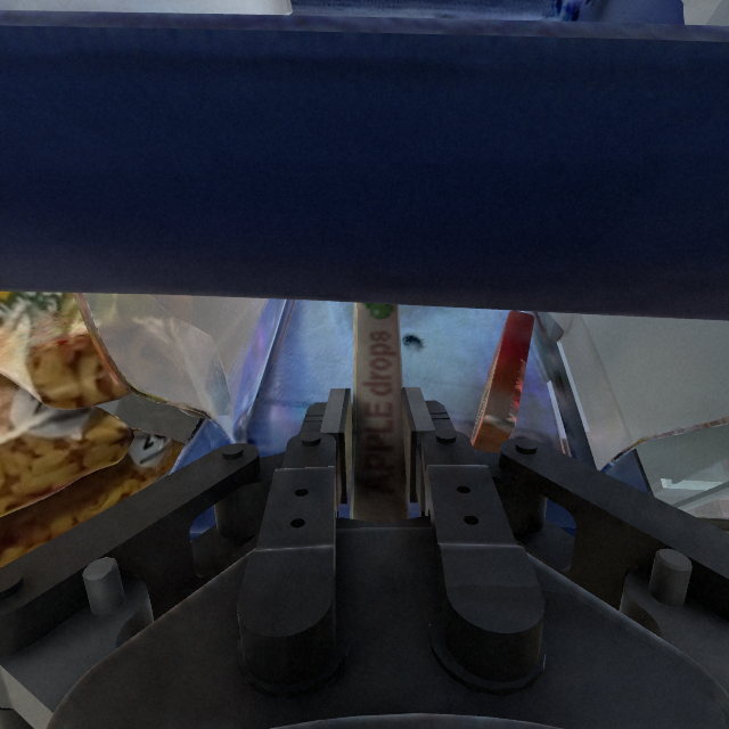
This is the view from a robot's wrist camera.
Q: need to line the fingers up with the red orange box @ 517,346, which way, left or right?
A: right
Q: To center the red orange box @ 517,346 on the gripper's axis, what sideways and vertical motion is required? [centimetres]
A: right: 5.6 centimetres, then up: 1.7 centimetres
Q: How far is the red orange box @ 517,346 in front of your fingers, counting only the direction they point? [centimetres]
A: 3.5 centimetres
